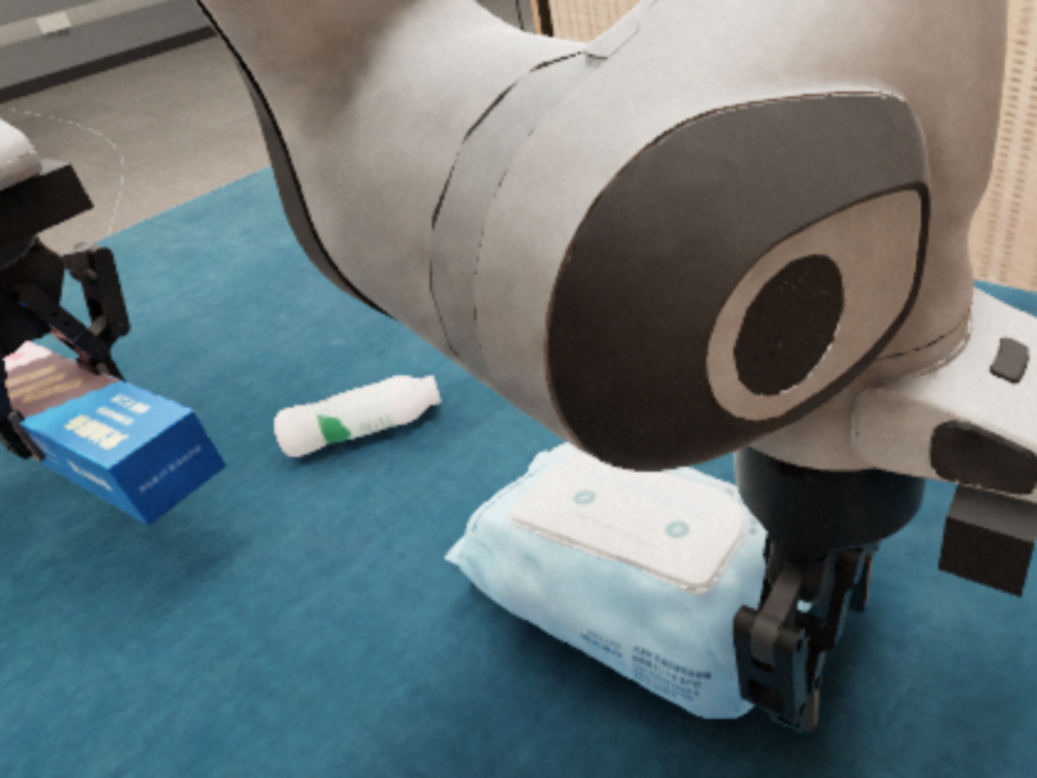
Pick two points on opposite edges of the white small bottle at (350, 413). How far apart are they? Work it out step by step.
True size ≈ 10.9 cm
Endpoints: (276, 437), (424, 391)
Apparent size = √((424 - 276)² + (437 - 391)²) = 155 px
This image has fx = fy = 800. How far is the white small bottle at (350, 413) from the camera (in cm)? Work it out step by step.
Distance = focal length × true size / apparent size = 800 × 10.9 / 155 = 56.3 cm
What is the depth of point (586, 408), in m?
0.165
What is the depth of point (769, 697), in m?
0.327
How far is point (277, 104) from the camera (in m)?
0.219
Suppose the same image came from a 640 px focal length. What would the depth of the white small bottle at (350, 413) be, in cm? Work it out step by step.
Distance = focal length × true size / apparent size = 640 × 10.9 / 155 = 45.0 cm
